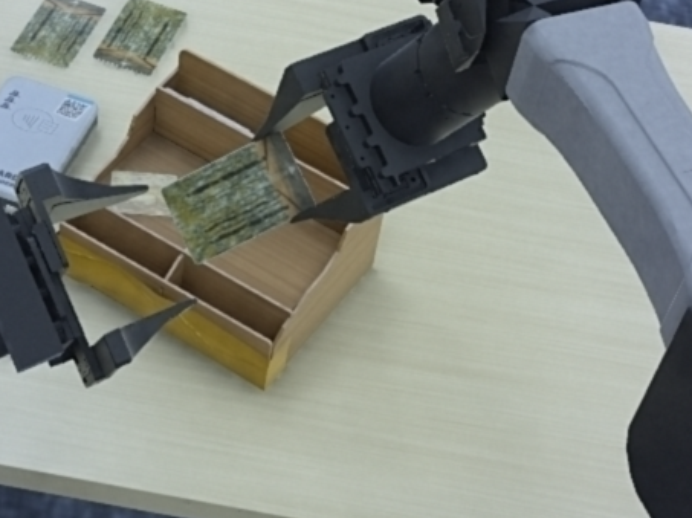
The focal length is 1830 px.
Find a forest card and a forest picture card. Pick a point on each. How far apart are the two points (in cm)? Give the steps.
Forest card: at (197, 203), depth ≈ 114.7 cm
Forest picture card: at (121, 48), depth ≈ 155.4 cm
Offset in the image plane ≈ 17.5 cm
Depth offset = 155.4 − 114.7 = 40.7 cm
Straight-line distance = √(offset in the image plane² + depth offset²) = √(17.5² + 40.7²) = 44.3 cm
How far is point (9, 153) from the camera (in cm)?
143.2
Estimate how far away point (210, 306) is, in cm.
131.6
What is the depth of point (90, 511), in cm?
213.3
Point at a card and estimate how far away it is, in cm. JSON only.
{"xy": [61, 12], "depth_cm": 157.7}
